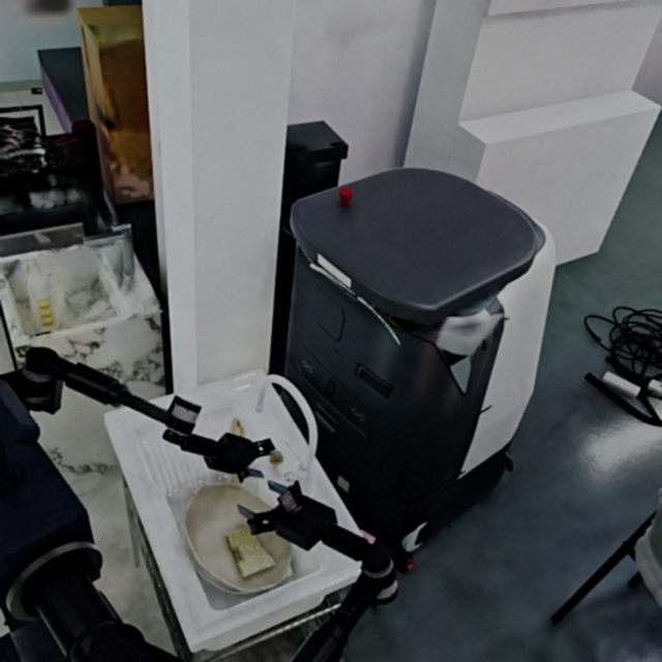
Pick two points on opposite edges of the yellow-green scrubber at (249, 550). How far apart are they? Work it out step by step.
True span: about 12.5 cm
Edge pixels: (240, 528), (258, 570)
Span in the image = sqrt((258 - 240)^2 + (570 - 528)^2) = 46 px
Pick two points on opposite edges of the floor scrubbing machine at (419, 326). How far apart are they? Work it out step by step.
True span: about 115.0 cm
Edge pixels: (419, 167), (419, 545)
Span in the image = 545 - 167 = 378 px
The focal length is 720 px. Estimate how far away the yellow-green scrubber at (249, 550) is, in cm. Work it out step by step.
Distance = focal length * true span / span in the image = 720 * 12.5 / 46 = 195.7 cm
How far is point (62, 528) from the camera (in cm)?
122.4
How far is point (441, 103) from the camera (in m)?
2.90
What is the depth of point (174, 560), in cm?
168.4
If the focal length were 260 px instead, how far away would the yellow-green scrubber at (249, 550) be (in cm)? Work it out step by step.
Distance = focal length * true span / span in the image = 260 * 12.5 / 46 = 70.7 cm
